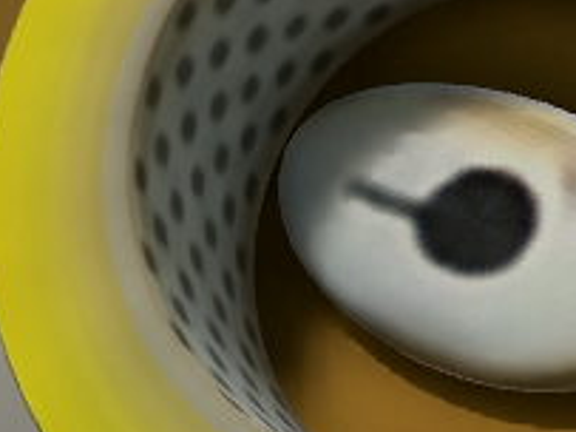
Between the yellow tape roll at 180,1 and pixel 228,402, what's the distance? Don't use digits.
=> forty-eight millimetres
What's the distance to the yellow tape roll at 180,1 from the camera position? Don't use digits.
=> two hundred fifteen millimetres
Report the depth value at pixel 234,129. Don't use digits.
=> two hundred forty millimetres
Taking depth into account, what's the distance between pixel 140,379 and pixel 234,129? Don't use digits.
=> forty-nine millimetres
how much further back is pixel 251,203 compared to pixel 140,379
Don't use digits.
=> forty-nine millimetres
